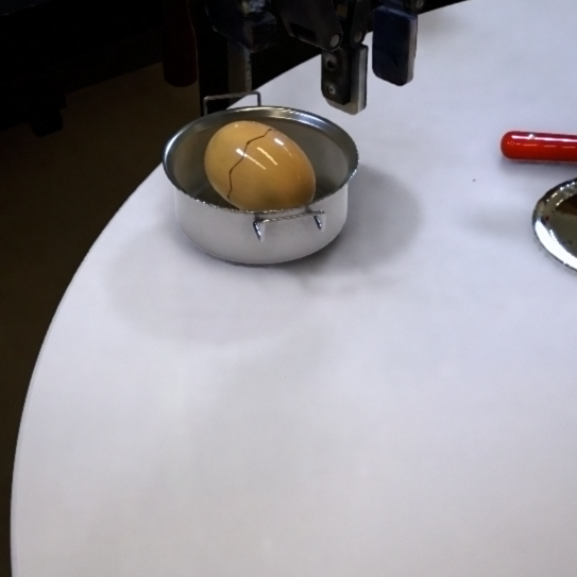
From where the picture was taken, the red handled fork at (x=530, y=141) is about 0.78 metres away.
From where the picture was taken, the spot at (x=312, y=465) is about 0.60 metres away.
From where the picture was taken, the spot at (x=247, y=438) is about 0.62 metres away.
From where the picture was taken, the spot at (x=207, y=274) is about 0.71 metres away.
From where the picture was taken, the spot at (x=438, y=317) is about 0.68 metres away.
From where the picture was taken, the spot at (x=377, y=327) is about 0.68 metres away.
